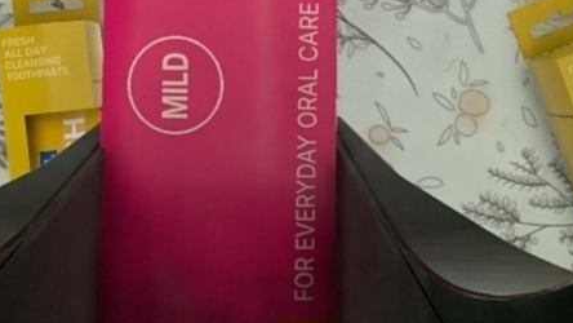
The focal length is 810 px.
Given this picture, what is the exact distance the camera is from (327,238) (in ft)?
0.411

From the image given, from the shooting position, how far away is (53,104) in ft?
1.002

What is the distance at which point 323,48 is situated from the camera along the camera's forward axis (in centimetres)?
12.2

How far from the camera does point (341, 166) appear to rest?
0.122m

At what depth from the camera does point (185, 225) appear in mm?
123

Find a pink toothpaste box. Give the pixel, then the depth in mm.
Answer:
(191, 164), 122 mm

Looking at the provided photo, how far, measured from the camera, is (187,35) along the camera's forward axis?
0.120 m

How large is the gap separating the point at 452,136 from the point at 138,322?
24.7 cm

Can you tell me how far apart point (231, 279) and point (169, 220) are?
1.3 centimetres

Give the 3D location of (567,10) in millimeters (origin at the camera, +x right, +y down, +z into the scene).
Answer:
(118, -64, 346)

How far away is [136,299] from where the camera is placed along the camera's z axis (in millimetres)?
124

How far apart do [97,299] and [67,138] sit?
0.205 m

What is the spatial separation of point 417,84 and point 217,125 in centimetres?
23.6

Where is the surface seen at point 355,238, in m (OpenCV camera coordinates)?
(0.009, 0.010, 0.112)

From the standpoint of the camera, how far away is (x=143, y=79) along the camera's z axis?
0.121 m
